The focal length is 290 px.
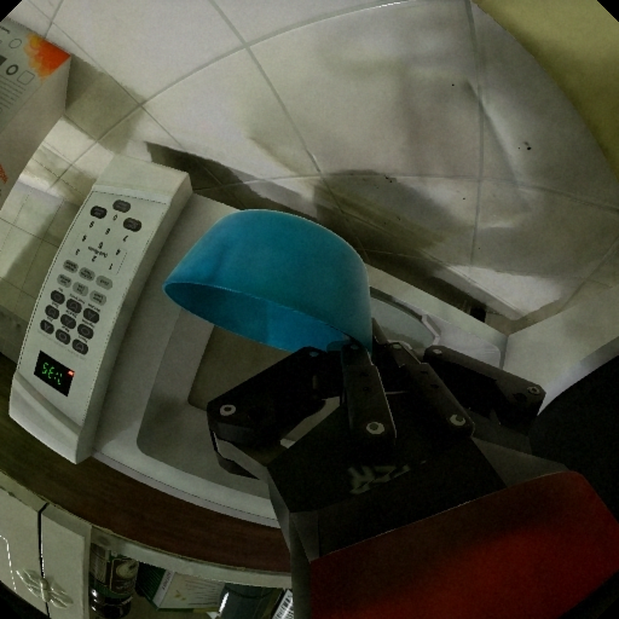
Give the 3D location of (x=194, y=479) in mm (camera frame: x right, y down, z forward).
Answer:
(-90, 132, 187)

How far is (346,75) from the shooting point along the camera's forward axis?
4.31 inches

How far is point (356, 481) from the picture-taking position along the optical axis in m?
0.062

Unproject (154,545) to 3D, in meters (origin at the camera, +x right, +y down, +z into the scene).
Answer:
(-0.141, 0.215, 0.175)

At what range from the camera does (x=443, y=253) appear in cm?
23.4

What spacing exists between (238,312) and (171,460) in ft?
0.441

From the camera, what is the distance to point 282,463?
0.070 m

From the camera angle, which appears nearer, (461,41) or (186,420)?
(461,41)

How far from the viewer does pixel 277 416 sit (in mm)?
110

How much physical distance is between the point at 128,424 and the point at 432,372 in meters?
0.213

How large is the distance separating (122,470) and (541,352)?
0.370 metres

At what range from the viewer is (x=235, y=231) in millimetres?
119

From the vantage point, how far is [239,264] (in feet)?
0.352

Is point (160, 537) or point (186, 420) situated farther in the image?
point (186, 420)

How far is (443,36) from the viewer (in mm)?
72

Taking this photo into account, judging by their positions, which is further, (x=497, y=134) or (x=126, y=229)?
(x=126, y=229)

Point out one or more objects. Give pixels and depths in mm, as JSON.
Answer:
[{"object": "blue bowl", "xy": [302, 299], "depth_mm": 106}]

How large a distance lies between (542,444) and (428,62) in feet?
0.951
